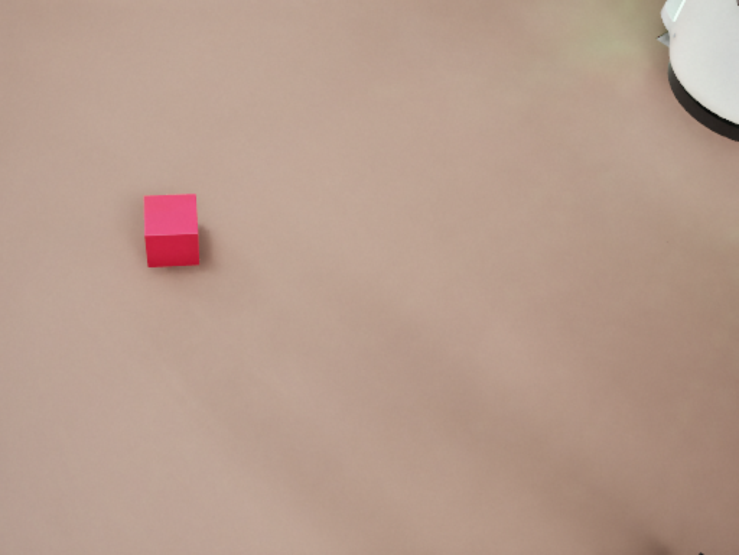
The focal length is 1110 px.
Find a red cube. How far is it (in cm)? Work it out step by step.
Position in the image: (162, 233)
Opposite edges: (169, 195), (172, 265)
Size in pixels = sqrt((172 - 169)^2 + (265 - 195)^2) = 70 px
True size: about 4.8 cm
Depth = focal length * true size / size in pixels = 1110 * 4.8 / 70 = 76.1 cm
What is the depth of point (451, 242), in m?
0.803
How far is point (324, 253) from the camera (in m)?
0.786
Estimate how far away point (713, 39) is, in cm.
86.2
